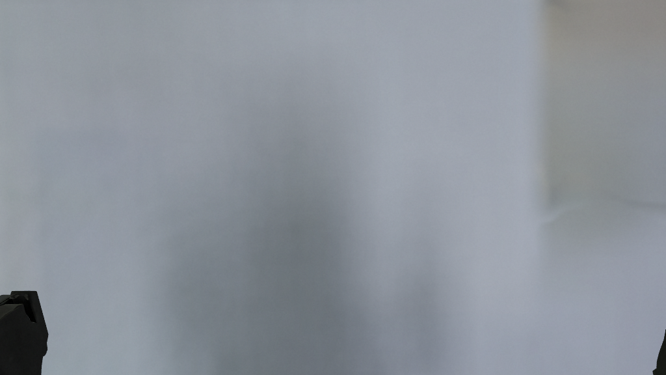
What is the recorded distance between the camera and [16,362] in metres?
0.093

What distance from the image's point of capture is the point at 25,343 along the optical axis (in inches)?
3.75

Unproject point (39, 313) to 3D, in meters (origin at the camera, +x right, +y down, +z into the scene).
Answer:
(-0.043, 0.018, 0.100)

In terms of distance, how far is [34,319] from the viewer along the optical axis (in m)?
0.099

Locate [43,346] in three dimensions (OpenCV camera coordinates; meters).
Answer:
(-0.043, 0.024, 0.101)

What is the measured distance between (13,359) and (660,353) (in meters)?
0.090

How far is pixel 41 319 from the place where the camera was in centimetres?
10.1

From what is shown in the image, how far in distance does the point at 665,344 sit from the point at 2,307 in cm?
9.2

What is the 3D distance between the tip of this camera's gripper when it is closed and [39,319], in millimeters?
45

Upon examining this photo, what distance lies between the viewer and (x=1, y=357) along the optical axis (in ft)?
0.292

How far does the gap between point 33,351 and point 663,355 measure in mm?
90

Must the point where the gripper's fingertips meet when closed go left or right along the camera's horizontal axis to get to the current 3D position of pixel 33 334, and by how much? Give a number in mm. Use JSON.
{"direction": "left", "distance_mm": 45}

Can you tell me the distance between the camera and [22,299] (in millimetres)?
97

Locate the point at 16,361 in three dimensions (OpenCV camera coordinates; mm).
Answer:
(-43, 24, 93)

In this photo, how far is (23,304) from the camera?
0.320 feet

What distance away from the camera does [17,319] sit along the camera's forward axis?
93 mm

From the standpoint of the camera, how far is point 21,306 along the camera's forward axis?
0.094 meters

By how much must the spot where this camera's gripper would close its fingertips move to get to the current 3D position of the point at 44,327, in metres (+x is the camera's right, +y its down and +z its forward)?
(-0.045, 0.000, 0.002)
